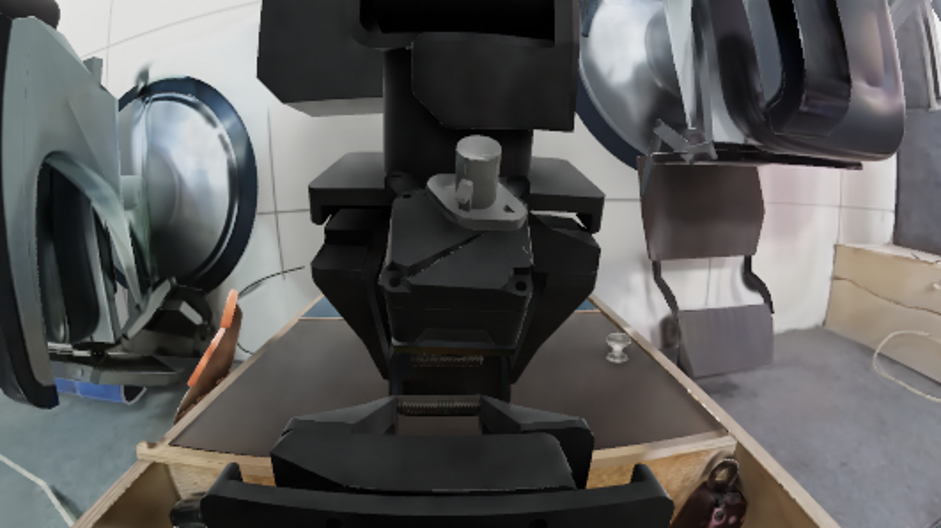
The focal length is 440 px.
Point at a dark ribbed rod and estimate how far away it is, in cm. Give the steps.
Pixel: (456, 406)
Endpoints: (397, 403), (479, 403)
Size in pixels = 479 - 397 = 82 px
Real size ≈ 3.4 cm
Depth = focal length * real size / size in pixels = 440 * 3.4 / 82 = 18.2 cm
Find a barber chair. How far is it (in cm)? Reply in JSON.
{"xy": [23, 151], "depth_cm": 34.7}
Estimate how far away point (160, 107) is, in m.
0.985
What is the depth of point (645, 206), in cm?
93.0
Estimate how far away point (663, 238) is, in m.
0.932
